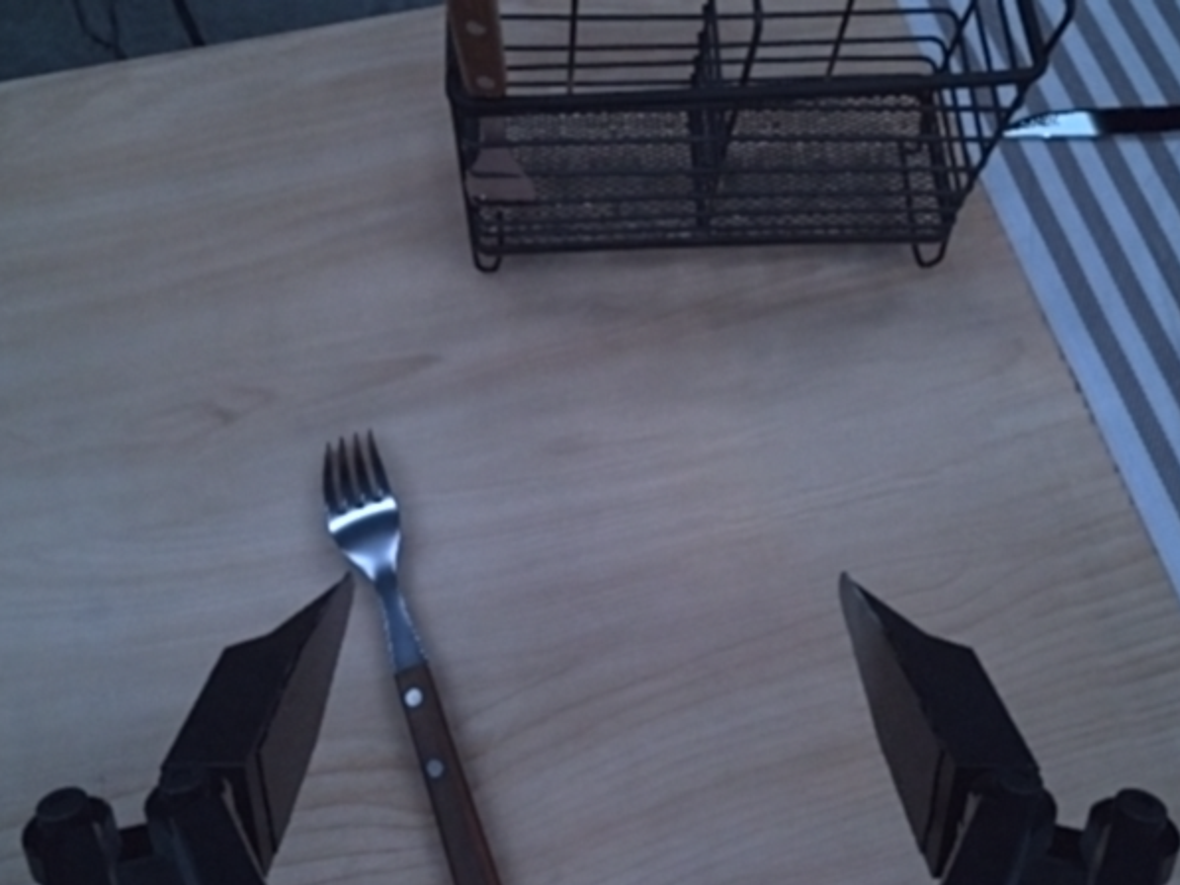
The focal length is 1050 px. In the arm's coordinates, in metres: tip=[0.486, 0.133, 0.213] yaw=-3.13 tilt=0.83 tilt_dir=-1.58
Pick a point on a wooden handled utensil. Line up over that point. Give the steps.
Wooden handled utensil: at (423, 708)
Where the gripper would land: (582, 731)
Gap right in the picture ≈ -0.058 m
Gap up in the picture ≈ 0.007 m
Picture right, in the arm's axes = (cos(yaw), sin(yaw)) = (cos(-3.13), sin(-3.13)) = (-1.000, -0.012)
Picture up, in the arm's axes = (-sin(yaw), cos(yaw)) = (0.012, -1.000)
Move = gap right × picture right + gap up × picture up = -0.058 × (-1.000, -0.012) + 0.007 × (0.012, -1.000) = (0.058, -0.006) m
Target = tip + move = (0.486, 0.133) + (0.058, -0.006) = (0.544, 0.127) m
Length of the move = √(0.058² + (-0.006)²) = 0.058 m
Lined up already (within 0.02 m)? 0.058 ≥ 0.02, so no
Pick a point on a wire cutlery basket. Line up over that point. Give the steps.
Wire cutlery basket: at (671, 101)
Where the gripper would land: (582, 731)
Gap right in the picture ≈ 0.028 m
Gap up in the picture ≈ 0.191 m
Picture right, in the arm's axes = (cos(yaw), sin(yaw)) = (cos(-3.13), sin(-3.13)) = (-1.000, -0.012)
Picture up, in the arm's axes = (-sin(yaw), cos(yaw)) = (0.012, -1.000)
Move = gap right × picture right + gap up × picture up = 0.028 × (-1.000, -0.012) + 0.191 × (0.012, -1.000) = (-0.026, -0.191) m
Target = tip + move = (0.486, 0.133) + (-0.026, -0.191) = (0.460, -0.058) m
Length of the move = √((-0.026)² + (-0.191)²) = 0.193 m
Lined up already (within 0.02 m)? 0.193 ≥ 0.02, so no
